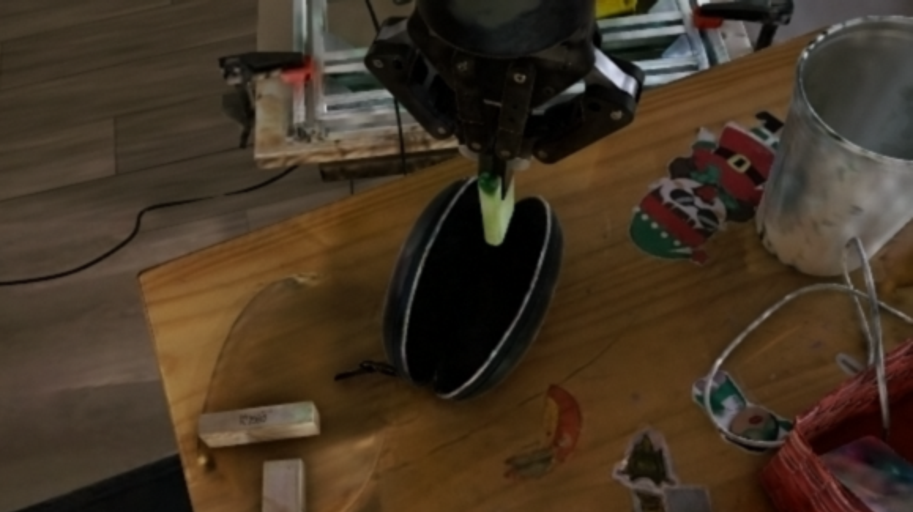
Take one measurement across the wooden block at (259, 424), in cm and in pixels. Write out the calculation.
Actual size: about 7.8 cm
Edges: (199, 432), (319, 417)
Apparent size = sqrt((319 - 199)^2 + (432 - 417)^2) = 121 px
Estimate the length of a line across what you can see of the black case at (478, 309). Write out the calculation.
Actual size: about 10.1 cm
Edges: (394, 266), (535, 338)
Apparent size = sqrt((535 - 394)^2 + (338 - 266)^2) = 158 px
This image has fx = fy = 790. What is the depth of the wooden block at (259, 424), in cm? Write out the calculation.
Depth = focal length * actual size / apparent size = 790 * 7.8 / 121 = 50.9 cm
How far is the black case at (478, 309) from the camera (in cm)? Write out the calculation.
Depth = focal length * actual size / apparent size = 790 * 10.1 / 158 = 50.5 cm
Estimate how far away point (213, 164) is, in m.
1.856
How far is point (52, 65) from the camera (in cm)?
206.0
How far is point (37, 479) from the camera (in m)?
1.528
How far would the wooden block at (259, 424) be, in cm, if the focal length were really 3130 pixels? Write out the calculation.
Depth = focal length * actual size / apparent size = 3130 * 7.8 / 121 = 201.8 cm
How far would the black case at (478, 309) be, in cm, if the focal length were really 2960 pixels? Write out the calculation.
Depth = focal length * actual size / apparent size = 2960 * 10.1 / 158 = 189.2 cm
